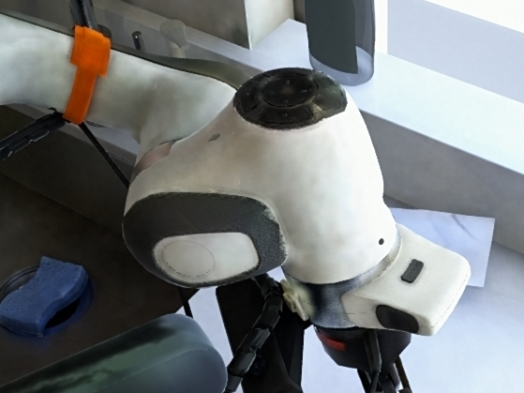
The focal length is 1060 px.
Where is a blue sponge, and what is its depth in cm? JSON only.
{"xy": [45, 301], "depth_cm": 131.1}
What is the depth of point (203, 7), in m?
1.19
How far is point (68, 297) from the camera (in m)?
1.32
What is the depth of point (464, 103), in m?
1.11
